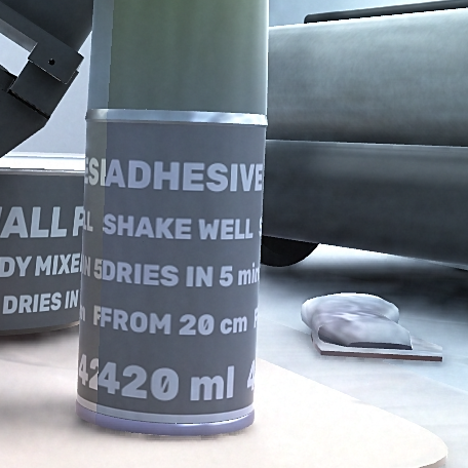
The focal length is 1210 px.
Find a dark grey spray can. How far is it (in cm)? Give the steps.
Pixel: (152, 332)
Opposite edges: (165, 436), (176, 110)
Apparent size = sqrt((176 - 165)**2 + (436 - 110)**2) = 326 px
Real size ~ 10.8 cm
Depth = focal length * real size / apparent size = 1210 * 10.8 / 326 = 40.1 cm
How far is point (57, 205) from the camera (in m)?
0.567
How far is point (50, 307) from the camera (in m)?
0.574
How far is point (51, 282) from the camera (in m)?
0.572
